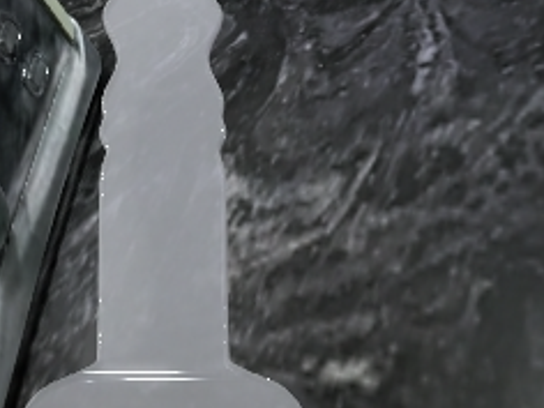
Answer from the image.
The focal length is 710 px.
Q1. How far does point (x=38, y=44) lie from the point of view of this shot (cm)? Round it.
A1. 24 cm.

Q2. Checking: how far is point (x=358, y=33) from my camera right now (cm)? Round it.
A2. 26 cm.

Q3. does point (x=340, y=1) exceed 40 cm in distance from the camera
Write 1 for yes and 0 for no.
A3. 0

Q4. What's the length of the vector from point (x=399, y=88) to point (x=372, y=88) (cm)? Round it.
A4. 1 cm.

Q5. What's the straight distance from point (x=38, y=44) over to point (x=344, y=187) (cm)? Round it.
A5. 11 cm.

